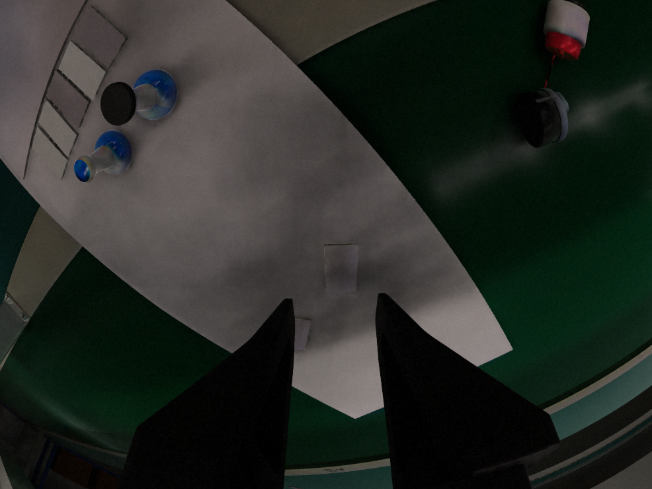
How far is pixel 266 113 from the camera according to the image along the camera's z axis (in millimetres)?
98

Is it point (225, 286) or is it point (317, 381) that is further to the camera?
point (317, 381)

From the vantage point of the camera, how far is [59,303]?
17.9cm

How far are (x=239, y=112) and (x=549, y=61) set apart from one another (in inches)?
5.00

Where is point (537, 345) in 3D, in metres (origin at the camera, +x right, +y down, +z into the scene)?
(0.168, 0.080, 0.185)

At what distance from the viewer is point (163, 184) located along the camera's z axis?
114 mm

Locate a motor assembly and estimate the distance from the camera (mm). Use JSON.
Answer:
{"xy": [565, 38], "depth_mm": 63}

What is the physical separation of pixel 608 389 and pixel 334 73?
53.3 centimetres

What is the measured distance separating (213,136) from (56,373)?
0.46m

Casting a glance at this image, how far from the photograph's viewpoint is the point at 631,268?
140 millimetres

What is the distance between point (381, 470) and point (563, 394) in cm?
29.9

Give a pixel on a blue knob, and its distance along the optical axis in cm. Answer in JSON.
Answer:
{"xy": [116, 146], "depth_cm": 9.7}

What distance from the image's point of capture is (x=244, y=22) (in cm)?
7.9

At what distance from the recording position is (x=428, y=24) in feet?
0.27

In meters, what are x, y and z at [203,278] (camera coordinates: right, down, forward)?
(-0.063, 0.018, 0.143)

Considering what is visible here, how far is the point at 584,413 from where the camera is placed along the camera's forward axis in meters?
0.31

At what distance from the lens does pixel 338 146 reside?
10.4 centimetres

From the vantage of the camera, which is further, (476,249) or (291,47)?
(476,249)
